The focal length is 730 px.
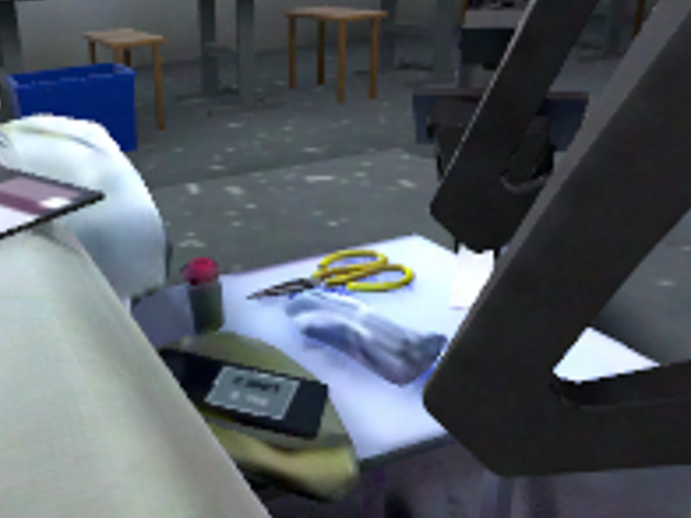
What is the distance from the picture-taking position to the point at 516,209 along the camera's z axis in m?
0.17

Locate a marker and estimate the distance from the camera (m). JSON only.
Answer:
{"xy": [206, 280], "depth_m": 0.795}

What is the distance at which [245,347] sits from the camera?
67.7 centimetres

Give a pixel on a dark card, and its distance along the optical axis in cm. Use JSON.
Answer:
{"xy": [1, 192], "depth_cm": 30.5}

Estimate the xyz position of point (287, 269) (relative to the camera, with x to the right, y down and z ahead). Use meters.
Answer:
(-0.077, 0.012, 0.879)

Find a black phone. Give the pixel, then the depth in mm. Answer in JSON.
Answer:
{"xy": [237, 385], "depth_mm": 609}

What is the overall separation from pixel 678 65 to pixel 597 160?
1.1 cm

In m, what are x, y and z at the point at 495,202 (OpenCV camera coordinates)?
(0.028, -0.012, 0.169)

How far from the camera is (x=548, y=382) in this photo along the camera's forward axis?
0.312ft

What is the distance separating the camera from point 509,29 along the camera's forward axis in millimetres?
446

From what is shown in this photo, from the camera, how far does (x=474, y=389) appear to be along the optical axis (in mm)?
98

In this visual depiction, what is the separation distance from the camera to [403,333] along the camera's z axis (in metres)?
0.69

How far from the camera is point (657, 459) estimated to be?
0.316 feet

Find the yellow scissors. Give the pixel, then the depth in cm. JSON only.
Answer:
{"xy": [343, 276], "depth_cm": 84.0}

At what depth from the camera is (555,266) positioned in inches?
3.45
